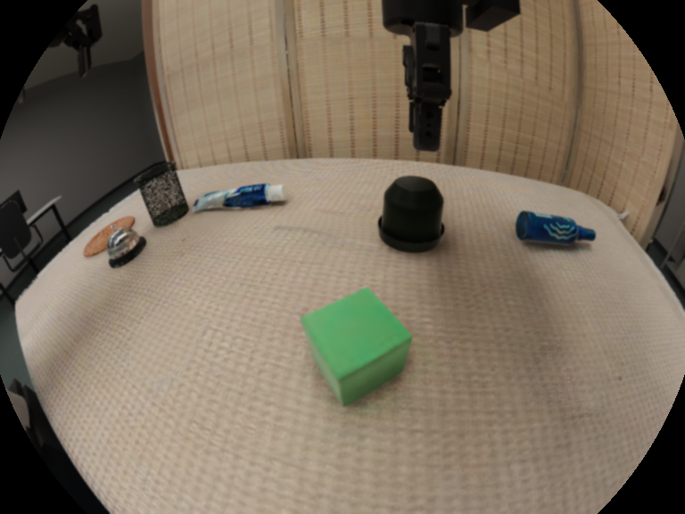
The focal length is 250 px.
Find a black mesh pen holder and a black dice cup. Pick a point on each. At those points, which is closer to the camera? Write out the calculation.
Black mesh pen holder: pixel (156, 224), depth ≈ 38.2 cm
Black dice cup: pixel (407, 219), depth ≈ 25.8 cm
Depths: 25.8 < 38.2
Closer: black dice cup
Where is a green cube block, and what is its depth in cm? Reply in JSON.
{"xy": [342, 337], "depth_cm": 14.1}
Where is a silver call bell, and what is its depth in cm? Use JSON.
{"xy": [120, 252], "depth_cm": 29.4}
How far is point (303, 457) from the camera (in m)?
0.123
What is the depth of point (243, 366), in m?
0.178
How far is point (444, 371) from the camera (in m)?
0.164
